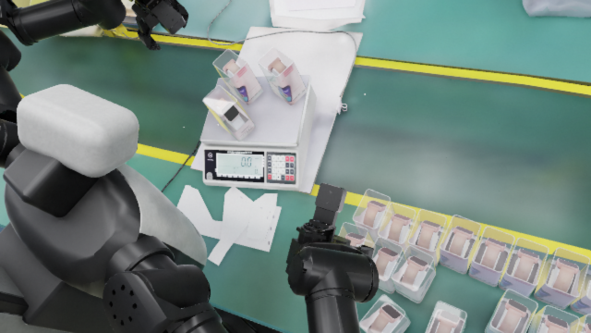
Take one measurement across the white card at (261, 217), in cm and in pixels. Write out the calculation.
Physical size ~ 13.0 cm
Edges: (257, 238), (266, 193)
Size in the image = sqrt((266 - 257)**2 + (238 - 193)**2) = 46 px
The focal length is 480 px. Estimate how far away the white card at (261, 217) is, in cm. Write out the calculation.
Depth = focal length * physical size / size in the image = 480 * 13.0 / 46 = 135.7 cm
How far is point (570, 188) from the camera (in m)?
1.162
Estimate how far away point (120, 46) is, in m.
1.816
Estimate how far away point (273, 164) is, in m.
1.319
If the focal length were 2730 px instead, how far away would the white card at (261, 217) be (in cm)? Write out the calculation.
Depth = focal length * physical size / size in the image = 2730 * 13.0 / 46 = 771.5 cm
